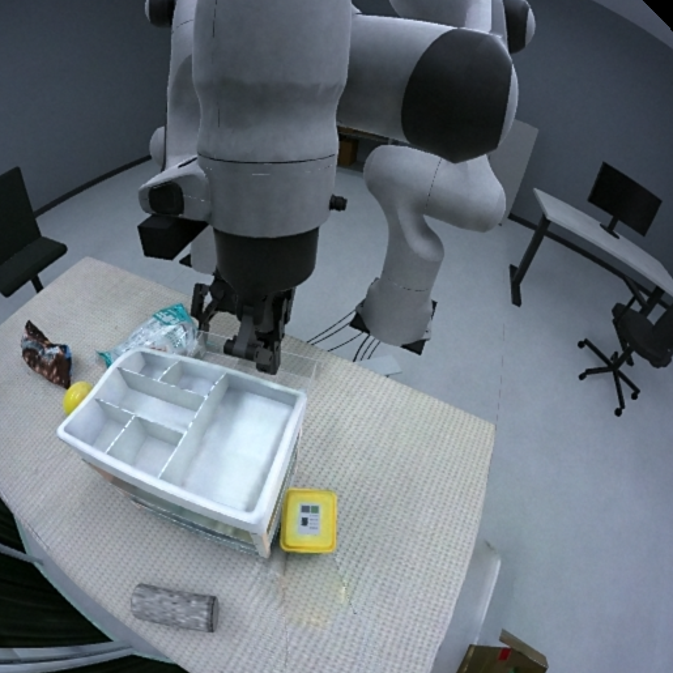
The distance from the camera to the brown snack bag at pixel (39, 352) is 51.0 centimeters.
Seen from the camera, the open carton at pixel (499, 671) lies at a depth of 54.2 centimeters.
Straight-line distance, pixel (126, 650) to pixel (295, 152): 129.5 centimeters.
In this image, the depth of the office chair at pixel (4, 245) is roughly 111.5 centimeters.
